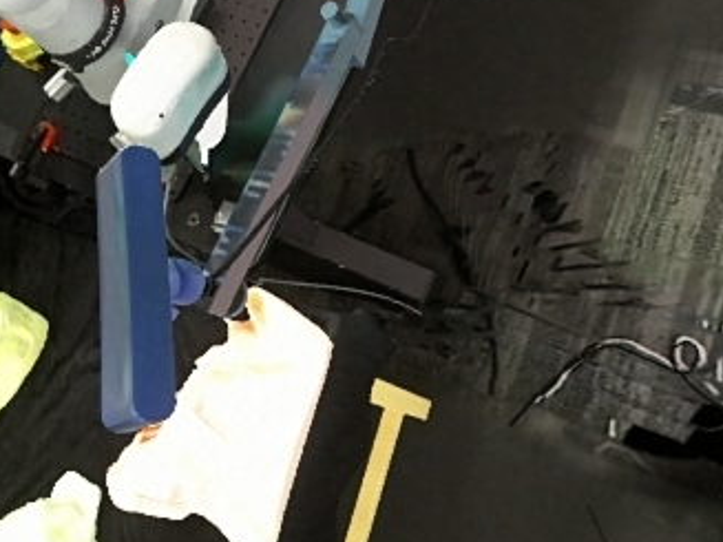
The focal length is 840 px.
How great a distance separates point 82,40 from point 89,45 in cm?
1.1

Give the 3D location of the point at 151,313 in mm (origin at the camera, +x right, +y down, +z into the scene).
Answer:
(-129, 25, 515)

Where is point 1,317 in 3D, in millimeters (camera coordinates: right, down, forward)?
(-450, 59, 1028)

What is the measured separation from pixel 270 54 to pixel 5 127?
47.2 centimetres

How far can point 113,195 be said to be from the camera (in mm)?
534

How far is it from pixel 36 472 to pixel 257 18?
2.252 ft

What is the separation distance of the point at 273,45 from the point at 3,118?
0.482 metres

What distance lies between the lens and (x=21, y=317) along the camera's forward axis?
1.062 m

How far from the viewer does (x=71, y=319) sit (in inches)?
43.28

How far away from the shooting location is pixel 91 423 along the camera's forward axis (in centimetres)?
105.8

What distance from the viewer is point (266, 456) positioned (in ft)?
3.108

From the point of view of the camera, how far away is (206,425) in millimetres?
946

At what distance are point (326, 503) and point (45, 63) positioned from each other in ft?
2.579

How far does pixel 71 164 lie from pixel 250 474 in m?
0.583

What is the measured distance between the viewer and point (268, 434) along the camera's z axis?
952 millimetres

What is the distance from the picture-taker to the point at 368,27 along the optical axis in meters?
0.669

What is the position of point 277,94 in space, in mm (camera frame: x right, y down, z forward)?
(-120, -254, 1181)

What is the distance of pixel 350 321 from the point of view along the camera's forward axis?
1.036 m
